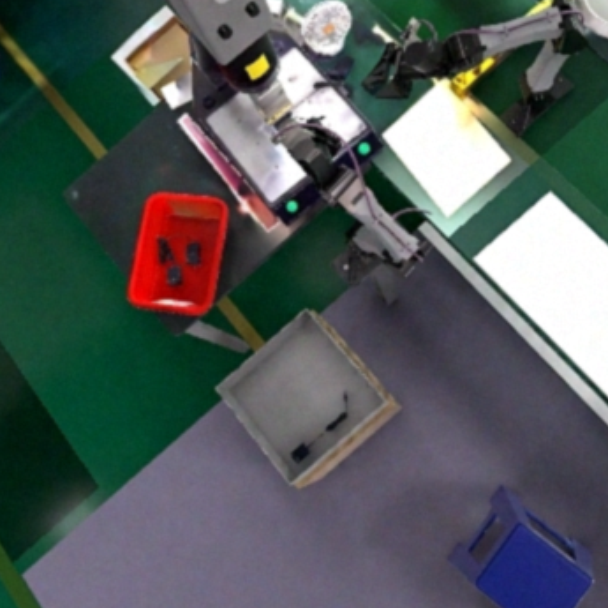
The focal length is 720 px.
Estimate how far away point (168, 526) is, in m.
2.750
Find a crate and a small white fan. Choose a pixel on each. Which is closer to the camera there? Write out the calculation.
Crate: pixel (311, 372), depth ≈ 230.7 cm
Small white fan: pixel (319, 39), depth ≈ 209.5 cm
Compare the depths: 209.5 < 230.7
Answer: small white fan
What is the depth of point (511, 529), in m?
2.102
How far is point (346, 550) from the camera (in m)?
2.597
